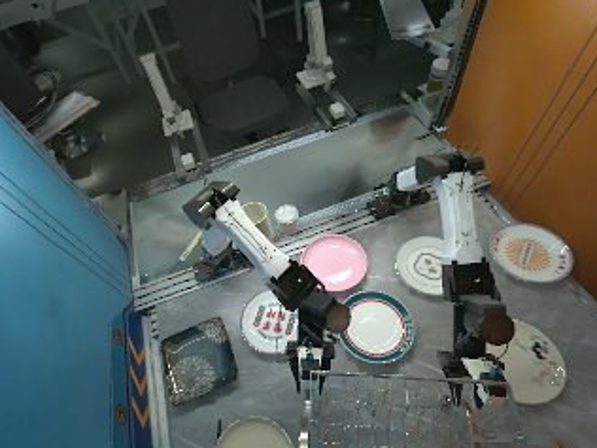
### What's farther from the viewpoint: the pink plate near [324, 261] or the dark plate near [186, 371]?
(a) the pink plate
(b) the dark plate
(a) the pink plate

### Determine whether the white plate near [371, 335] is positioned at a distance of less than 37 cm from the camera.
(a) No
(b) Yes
(a) No

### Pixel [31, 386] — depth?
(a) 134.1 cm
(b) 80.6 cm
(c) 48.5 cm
(c) 48.5 cm

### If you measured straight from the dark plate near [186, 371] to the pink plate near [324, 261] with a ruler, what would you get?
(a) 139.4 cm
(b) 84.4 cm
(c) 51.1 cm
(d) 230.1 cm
(c) 51.1 cm

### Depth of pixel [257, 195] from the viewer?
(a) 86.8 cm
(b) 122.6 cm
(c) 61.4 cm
(b) 122.6 cm

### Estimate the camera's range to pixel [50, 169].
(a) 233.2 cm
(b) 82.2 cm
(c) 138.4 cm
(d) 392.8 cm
(b) 82.2 cm

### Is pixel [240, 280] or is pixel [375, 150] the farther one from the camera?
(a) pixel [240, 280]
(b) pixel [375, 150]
(b) pixel [375, 150]

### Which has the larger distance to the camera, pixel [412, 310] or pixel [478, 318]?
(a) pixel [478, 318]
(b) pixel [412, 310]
(b) pixel [412, 310]

